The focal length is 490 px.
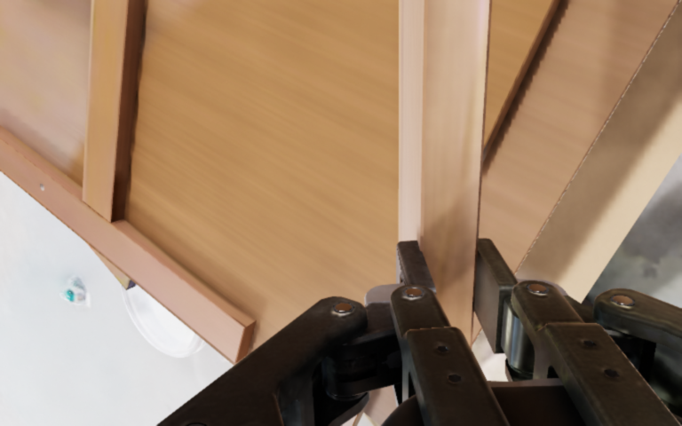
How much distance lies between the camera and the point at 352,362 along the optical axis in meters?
0.117

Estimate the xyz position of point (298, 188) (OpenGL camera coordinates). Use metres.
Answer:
(-0.035, 0.020, -0.403)

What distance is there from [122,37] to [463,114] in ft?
1.315

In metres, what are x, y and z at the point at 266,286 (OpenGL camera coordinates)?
(-0.069, -0.068, -0.456)

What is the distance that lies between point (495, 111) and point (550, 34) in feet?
0.174

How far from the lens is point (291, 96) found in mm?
381

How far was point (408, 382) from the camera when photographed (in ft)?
0.326

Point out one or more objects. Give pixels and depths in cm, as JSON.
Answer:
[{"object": "brown wooden plank", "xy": [23, 169], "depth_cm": 60.9}]

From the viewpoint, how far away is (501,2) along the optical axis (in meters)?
0.283

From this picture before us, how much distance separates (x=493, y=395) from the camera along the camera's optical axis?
0.082 m

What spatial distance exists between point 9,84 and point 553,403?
0.712 m

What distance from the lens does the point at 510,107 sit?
0.314m

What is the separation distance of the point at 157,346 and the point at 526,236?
3.896ft

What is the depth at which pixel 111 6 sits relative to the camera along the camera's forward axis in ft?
1.436

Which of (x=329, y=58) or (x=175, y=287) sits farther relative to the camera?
(x=175, y=287)

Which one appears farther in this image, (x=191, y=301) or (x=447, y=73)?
(x=191, y=301)

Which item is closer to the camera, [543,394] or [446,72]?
[543,394]

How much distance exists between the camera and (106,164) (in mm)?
510
